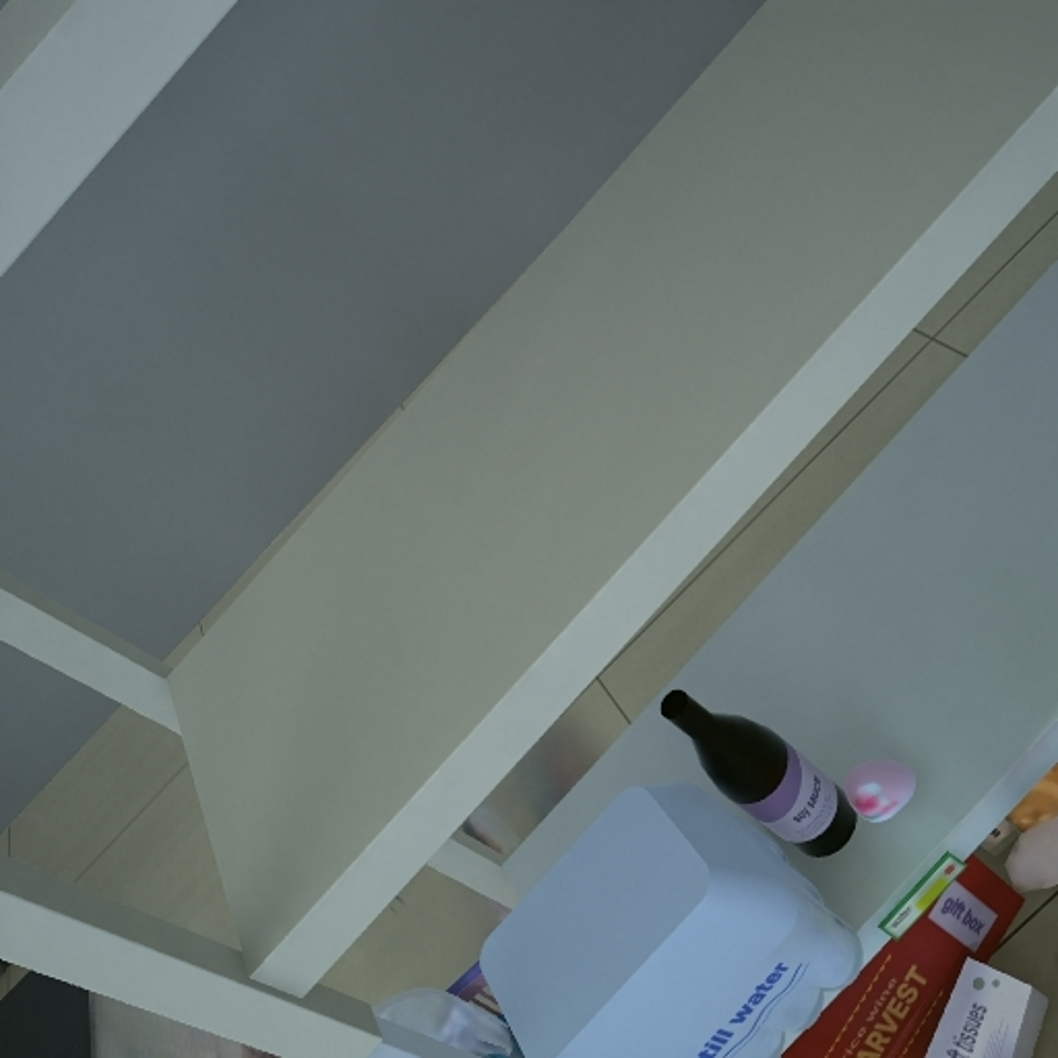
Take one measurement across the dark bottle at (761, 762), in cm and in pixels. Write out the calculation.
True span: about 7.3 cm
Edge pixels: (731, 799), (782, 737)
Span in pixels = sqrt((782 - 731)^2 + (799 - 737)^2) = 80 px
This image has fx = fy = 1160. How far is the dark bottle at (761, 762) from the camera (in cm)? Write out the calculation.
Depth = focal length * true span / span in pixels = 1160 * 7.3 / 80 = 105.8 cm
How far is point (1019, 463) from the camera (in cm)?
123.1
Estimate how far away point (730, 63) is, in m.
1.047
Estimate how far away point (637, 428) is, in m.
0.843
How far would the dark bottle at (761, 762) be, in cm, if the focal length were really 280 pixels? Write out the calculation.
Depth = focal length * true span / span in pixels = 280 * 7.3 / 80 = 25.6 cm
